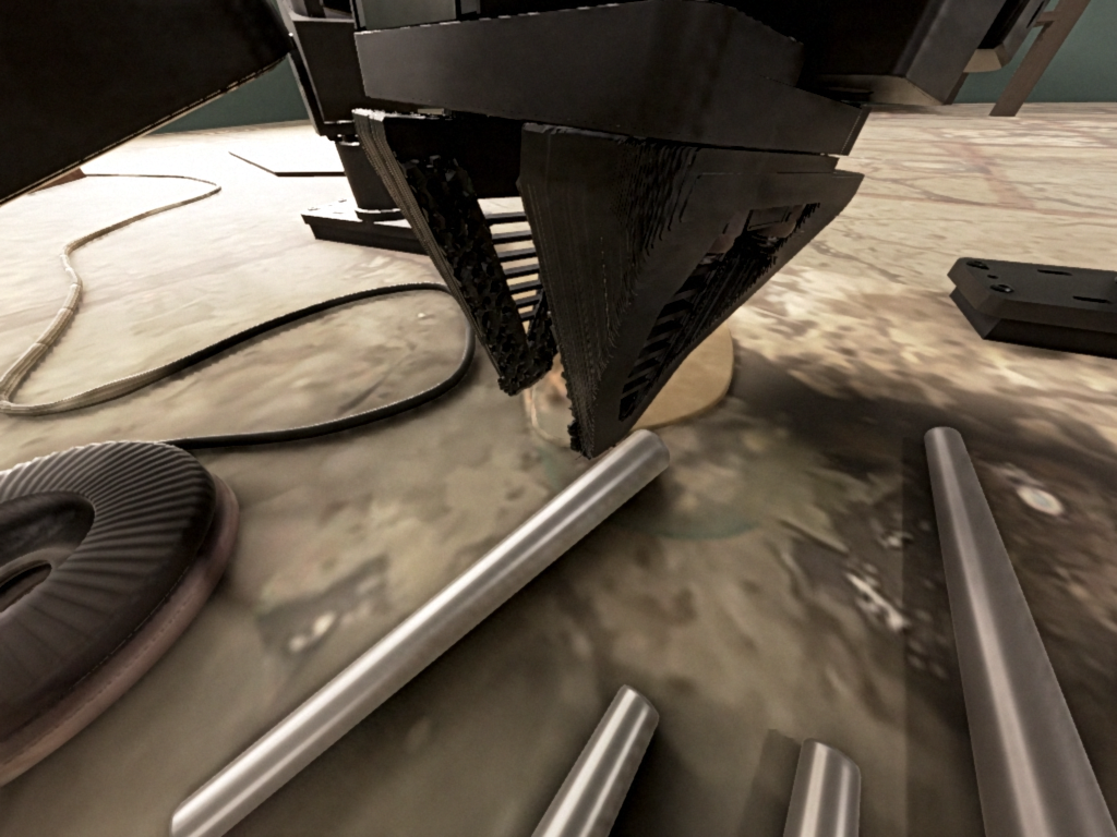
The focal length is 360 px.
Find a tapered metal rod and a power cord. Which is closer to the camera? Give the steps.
Tapered metal rod: pixel (468, 606), depth ≈ 9.8 cm
Power cord: pixel (128, 385), depth ≈ 19.0 cm
Compare the depths: 9.8 < 19.0
Answer: tapered metal rod
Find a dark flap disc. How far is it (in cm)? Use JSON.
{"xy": [74, 508], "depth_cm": 12.4}
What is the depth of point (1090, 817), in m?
0.065
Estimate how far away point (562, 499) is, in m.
0.118
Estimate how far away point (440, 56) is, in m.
0.047
